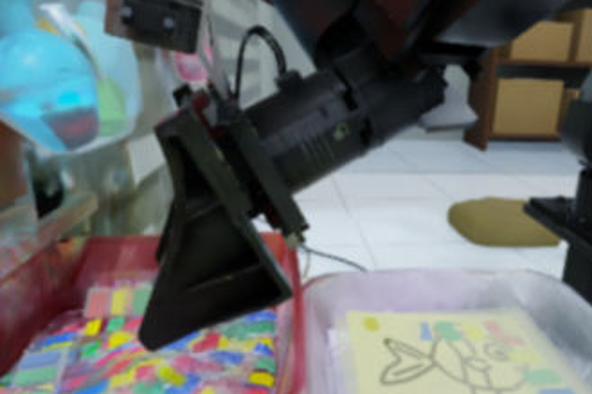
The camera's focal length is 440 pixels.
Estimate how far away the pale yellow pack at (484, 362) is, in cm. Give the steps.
Physical size ~ 12.4 cm
Edge pixels: (344, 374), (564, 356)
Apparent size = sqrt((564 - 344)**2 + (374 - 356)**2) = 221 px
Depth = focal length * physical size / apparent size = 440 * 12.4 / 221 = 24.7 cm
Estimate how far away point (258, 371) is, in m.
0.275
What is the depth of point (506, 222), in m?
1.129
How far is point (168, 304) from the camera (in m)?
0.216
